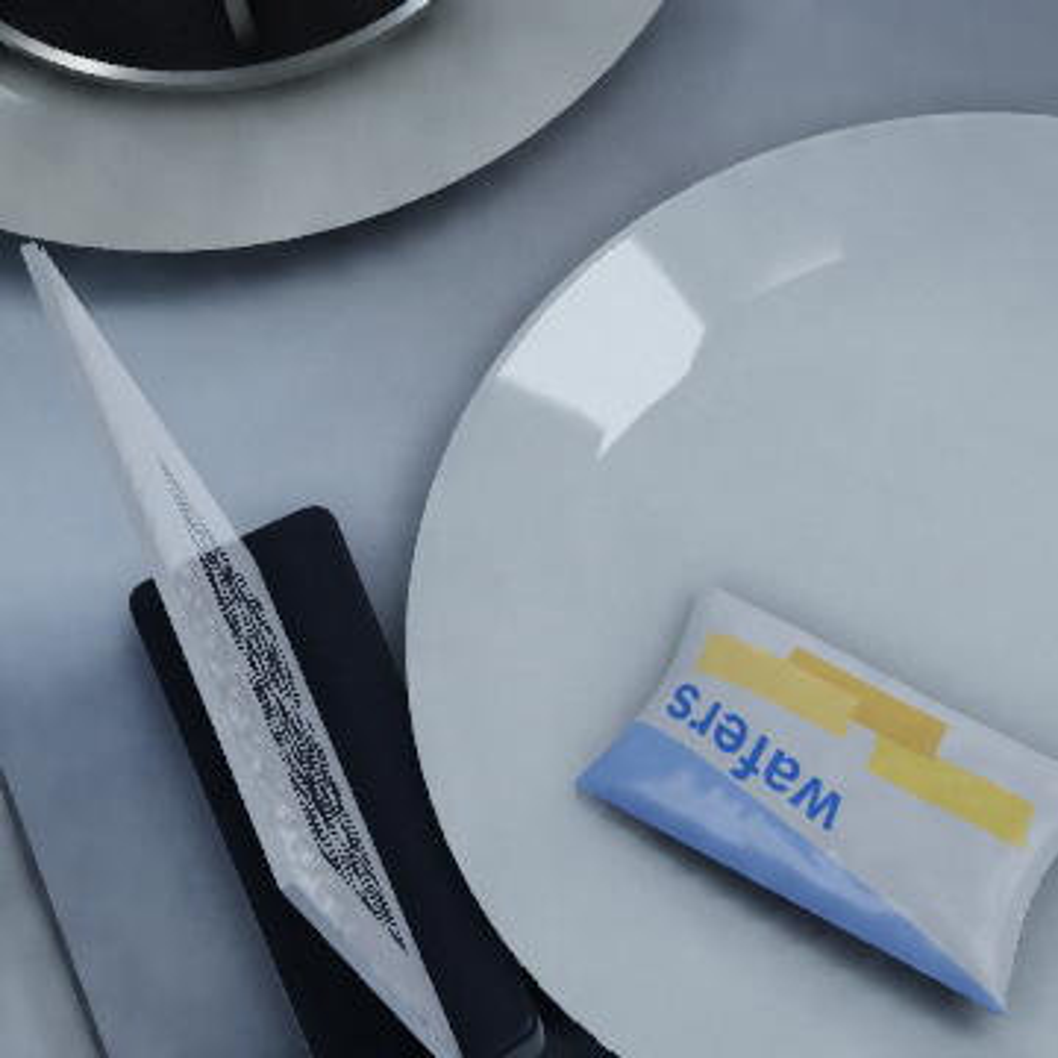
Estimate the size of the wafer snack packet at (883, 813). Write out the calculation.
Physical span: about 10.4 cm
Edges: (653, 697), (1034, 890)
Span in pixels = sqrt((1034 - 653)^2 + (890 - 697)^2) = 427 px
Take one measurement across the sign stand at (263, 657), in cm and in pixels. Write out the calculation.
Physical span: about 5.4 cm
Edges: (164, 698), (375, 612)
Span in pixels = sqrt((375 - 164)^2 + (698 - 612)^2) = 228 px
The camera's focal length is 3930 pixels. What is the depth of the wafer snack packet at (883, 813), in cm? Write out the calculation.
Depth = focal length * physical span / span in pixels = 3930 * 10.4 / 427 = 95.7 cm
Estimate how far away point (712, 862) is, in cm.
93.5
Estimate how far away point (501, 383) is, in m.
0.97
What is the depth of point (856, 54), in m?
1.04
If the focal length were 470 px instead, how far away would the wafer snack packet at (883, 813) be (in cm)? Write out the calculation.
Depth = focal length * physical span / span in pixels = 470 * 10.4 / 427 = 11.4 cm
